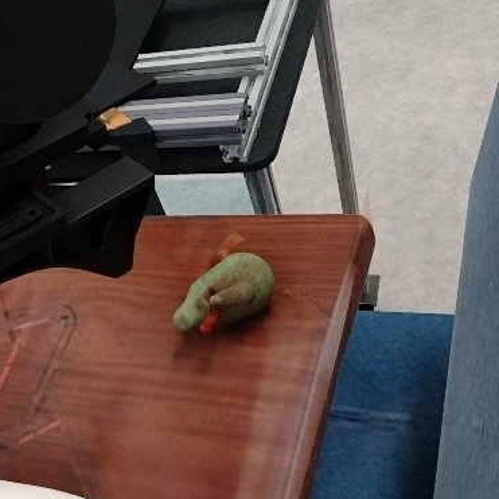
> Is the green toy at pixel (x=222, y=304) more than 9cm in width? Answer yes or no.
no
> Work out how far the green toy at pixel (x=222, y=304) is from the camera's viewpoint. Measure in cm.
Seen from the camera, the green toy at pixel (x=222, y=304) lies at a depth of 44.6cm.
